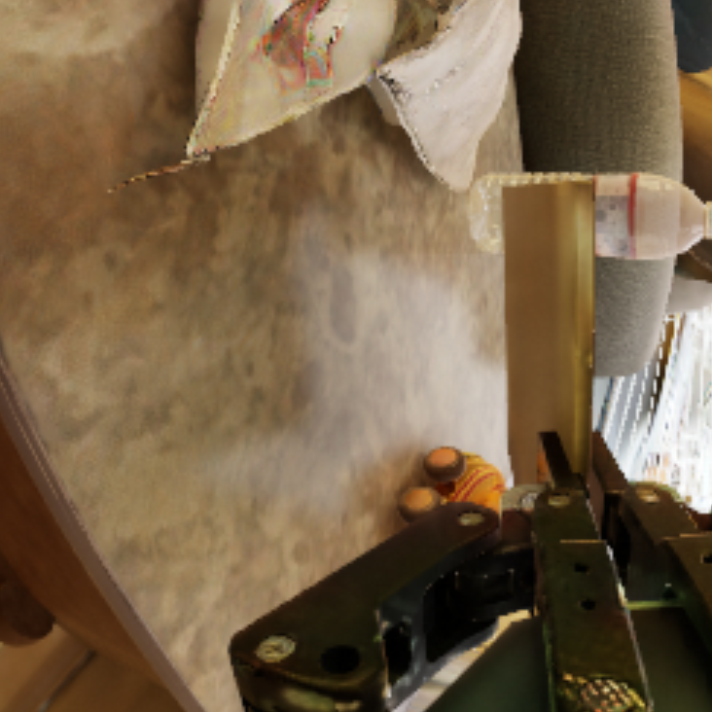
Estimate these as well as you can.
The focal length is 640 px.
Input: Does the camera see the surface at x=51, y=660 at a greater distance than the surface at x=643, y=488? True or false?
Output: true
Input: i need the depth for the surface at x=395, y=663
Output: Approximately 0.103m.
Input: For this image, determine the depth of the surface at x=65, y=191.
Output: 0.188m or so.
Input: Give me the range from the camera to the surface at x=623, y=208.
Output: Roughly 0.408m from the viewpoint.
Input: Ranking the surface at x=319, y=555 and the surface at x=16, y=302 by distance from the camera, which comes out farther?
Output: Probably the surface at x=319, y=555.
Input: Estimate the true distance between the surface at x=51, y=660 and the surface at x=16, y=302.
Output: 0.660m
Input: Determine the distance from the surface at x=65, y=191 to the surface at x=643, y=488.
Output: approx 0.186m
